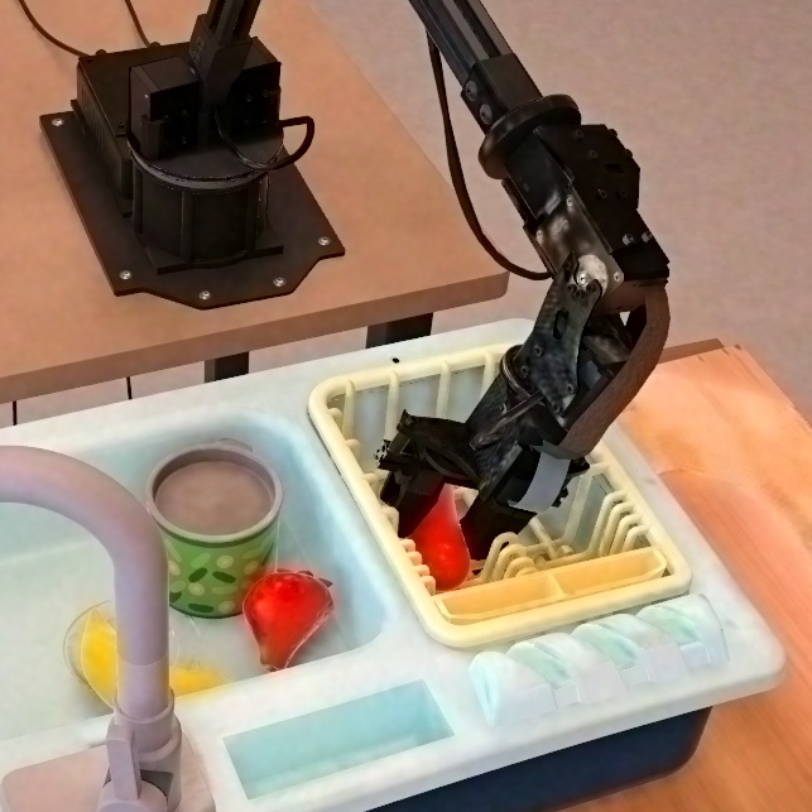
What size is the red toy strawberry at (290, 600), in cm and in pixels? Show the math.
True size ≈ 4.1 cm
Opposite edges: (256, 642), (313, 574)
Apparent size = √((313 − 256)² + (642 − 574)²) = 89 px
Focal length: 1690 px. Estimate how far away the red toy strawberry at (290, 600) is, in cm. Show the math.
Depth = focal length × true size / apparent size = 1690 × 4.1 / 89 = 77.9 cm
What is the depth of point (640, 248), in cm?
71.3
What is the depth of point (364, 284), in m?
1.096
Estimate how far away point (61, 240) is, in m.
1.116
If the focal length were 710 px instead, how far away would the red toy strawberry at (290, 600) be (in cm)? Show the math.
Depth = focal length × true size / apparent size = 710 × 4.1 / 89 = 32.7 cm
